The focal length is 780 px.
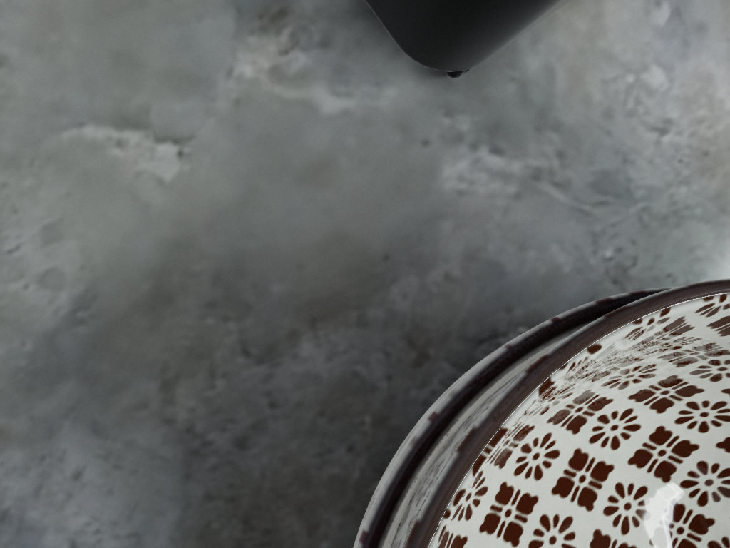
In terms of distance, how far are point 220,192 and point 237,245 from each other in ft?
0.039

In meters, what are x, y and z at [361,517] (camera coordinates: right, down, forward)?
(-0.001, 0.054, 0.172)

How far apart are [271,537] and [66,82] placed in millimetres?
106

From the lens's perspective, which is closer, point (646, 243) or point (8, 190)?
point (8, 190)

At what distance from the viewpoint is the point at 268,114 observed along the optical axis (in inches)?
6.72

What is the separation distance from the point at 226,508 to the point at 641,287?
109 millimetres

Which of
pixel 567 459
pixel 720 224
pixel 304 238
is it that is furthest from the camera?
pixel 720 224

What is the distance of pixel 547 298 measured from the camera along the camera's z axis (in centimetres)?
18.2

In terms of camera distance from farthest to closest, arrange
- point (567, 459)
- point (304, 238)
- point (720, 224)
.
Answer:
point (720, 224)
point (304, 238)
point (567, 459)

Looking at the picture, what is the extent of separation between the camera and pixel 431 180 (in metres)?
0.178

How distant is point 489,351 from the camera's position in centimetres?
17.9

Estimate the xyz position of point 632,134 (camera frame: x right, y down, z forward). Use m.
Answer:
(0.064, -0.034, 0.188)

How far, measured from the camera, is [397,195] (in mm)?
176

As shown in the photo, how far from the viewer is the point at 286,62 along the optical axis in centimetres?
17.2

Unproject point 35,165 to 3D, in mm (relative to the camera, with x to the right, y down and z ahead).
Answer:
(-68, -22, 161)

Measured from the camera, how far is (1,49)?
0.160m

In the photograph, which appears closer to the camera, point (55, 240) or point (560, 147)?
point (55, 240)

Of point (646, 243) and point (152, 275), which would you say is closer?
point (152, 275)

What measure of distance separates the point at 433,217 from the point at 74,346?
82 mm

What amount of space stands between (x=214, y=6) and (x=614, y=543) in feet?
0.456

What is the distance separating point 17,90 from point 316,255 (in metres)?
0.070

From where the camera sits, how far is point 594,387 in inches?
5.45

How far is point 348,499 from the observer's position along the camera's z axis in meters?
0.172
